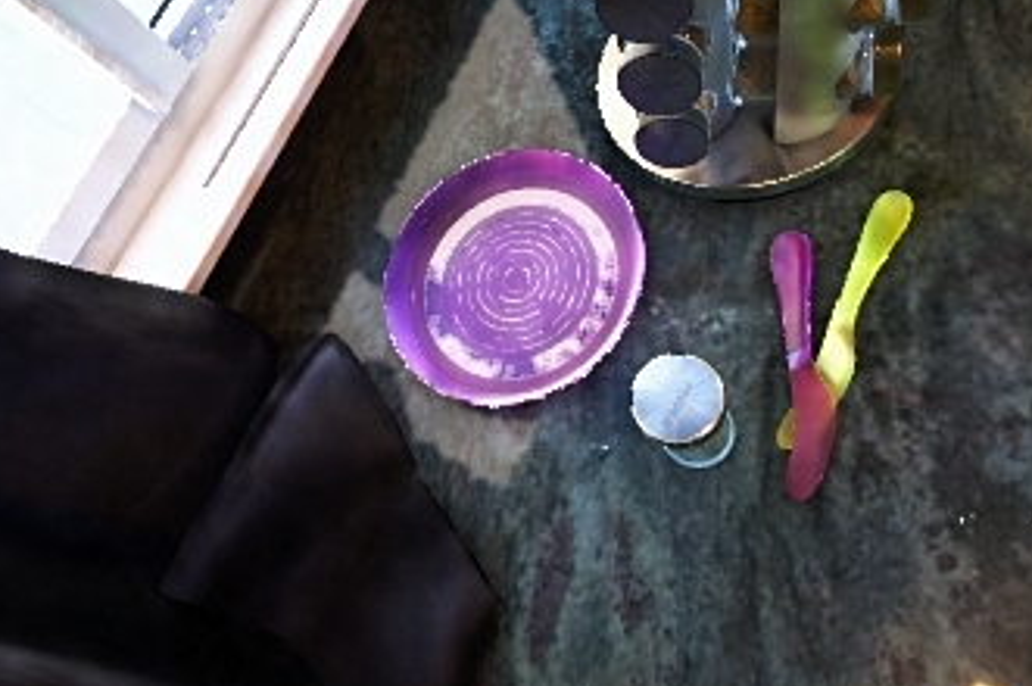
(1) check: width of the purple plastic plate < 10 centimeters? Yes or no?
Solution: no
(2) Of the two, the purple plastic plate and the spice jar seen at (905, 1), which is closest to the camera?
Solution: the spice jar
